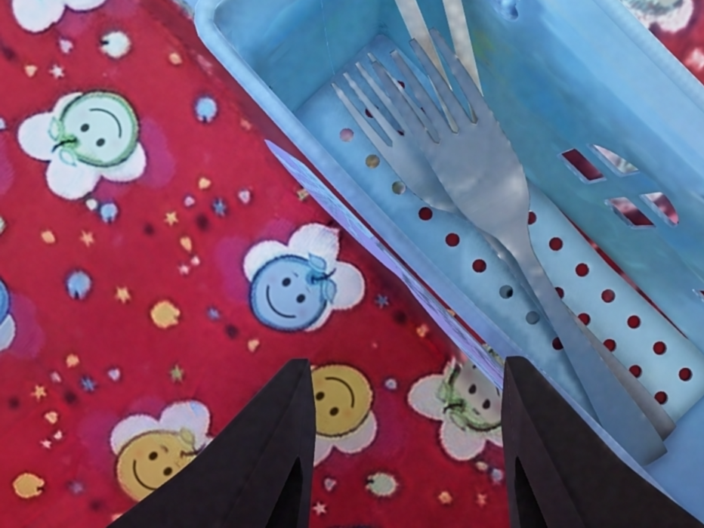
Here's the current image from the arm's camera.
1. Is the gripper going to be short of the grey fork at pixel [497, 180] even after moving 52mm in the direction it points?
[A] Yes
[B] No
[A]
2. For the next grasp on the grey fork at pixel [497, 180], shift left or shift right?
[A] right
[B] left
[A]
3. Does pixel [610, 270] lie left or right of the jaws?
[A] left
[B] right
[B]
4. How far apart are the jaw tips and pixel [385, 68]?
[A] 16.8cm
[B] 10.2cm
[A]
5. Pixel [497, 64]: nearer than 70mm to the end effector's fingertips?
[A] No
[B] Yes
[A]
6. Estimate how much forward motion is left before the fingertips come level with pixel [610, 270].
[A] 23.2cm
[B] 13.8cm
[B]
